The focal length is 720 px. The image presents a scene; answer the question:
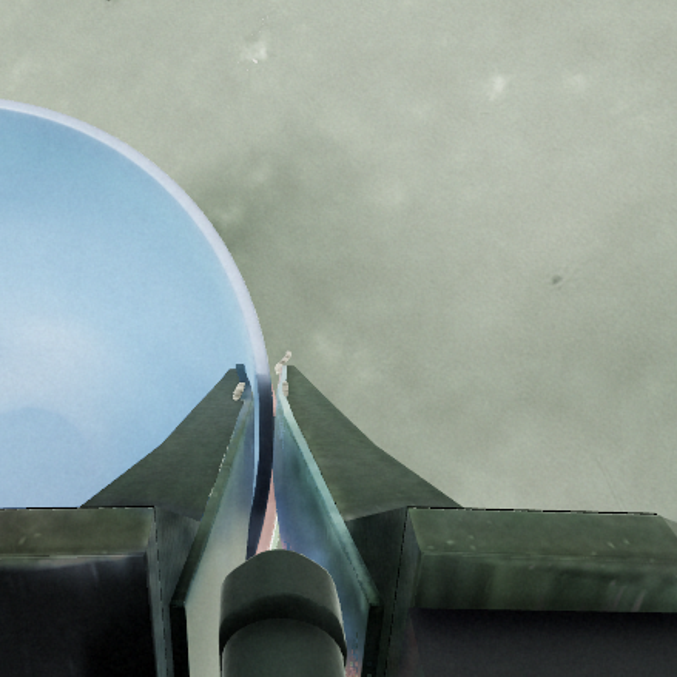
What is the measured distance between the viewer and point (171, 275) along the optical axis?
0.17 metres

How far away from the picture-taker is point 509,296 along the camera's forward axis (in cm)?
27.8

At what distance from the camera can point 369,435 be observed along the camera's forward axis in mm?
261

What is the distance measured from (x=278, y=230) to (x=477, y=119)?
3.65 inches

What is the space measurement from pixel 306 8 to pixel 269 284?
0.430 ft

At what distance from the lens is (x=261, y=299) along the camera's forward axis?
0.906 feet

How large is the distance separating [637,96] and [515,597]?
0.960 feet

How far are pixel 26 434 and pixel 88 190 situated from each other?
7.3 cm

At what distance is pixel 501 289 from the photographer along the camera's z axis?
0.28 metres

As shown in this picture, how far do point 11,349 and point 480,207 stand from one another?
182 mm

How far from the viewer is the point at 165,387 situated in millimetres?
187

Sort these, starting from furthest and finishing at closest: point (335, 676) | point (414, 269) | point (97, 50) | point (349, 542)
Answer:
point (97, 50), point (414, 269), point (349, 542), point (335, 676)

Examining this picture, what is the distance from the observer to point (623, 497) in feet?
0.84

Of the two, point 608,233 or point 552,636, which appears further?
point 608,233

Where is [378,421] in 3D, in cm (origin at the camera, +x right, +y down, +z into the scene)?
(1.3, 3.0, 26.2)

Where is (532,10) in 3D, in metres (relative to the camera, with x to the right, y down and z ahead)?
(0.080, -0.138, 0.319)

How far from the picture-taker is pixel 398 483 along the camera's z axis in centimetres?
9.0

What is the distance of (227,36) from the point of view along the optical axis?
0.31 metres

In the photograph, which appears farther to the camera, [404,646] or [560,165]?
[560,165]

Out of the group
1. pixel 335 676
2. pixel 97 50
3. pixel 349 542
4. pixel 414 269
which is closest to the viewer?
pixel 335 676

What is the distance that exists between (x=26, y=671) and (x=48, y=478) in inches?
5.59

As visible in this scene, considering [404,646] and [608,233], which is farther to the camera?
[608,233]

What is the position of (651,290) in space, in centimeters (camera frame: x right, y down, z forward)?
(11.2, -1.7, 28.0)
